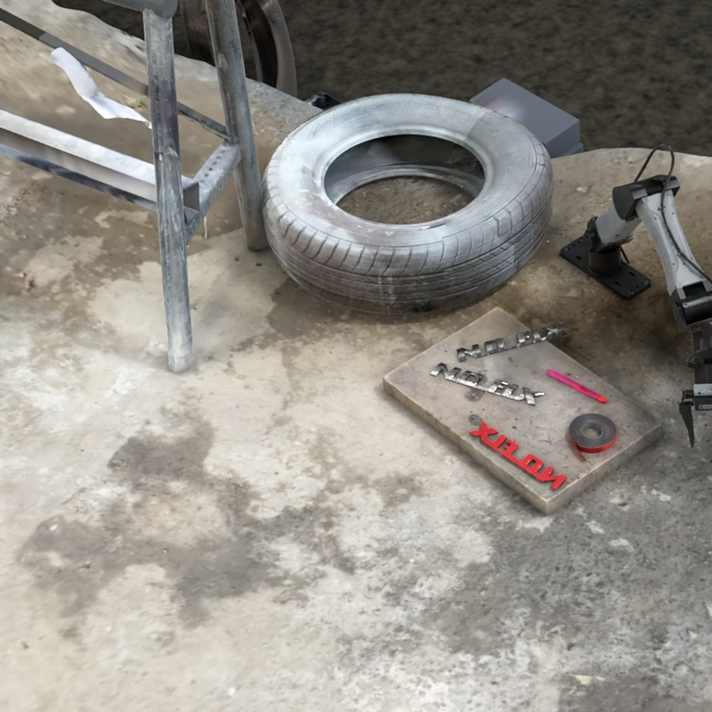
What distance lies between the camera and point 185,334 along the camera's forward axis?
4.515 meters

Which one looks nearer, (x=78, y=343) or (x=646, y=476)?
(x=646, y=476)

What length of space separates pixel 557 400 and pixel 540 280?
0.377 metres

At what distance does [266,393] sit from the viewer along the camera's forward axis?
450.7 cm

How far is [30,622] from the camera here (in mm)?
4144

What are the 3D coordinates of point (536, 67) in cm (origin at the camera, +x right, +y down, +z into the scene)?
(44.3, -70.9, 576.5)

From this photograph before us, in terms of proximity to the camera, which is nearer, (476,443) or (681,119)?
(476,443)

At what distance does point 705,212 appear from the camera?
4777mm

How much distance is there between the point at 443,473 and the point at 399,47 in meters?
1.835

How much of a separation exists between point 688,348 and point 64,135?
1.264 meters

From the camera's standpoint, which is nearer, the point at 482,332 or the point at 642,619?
the point at 642,619

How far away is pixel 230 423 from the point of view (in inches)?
175.49

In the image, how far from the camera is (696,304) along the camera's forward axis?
164.37 inches

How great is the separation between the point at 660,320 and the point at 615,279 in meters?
0.141

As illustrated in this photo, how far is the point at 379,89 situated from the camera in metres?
5.743

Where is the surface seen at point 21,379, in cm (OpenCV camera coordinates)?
(-65.5, 4.6, 459.4)

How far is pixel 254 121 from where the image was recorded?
5.117 m
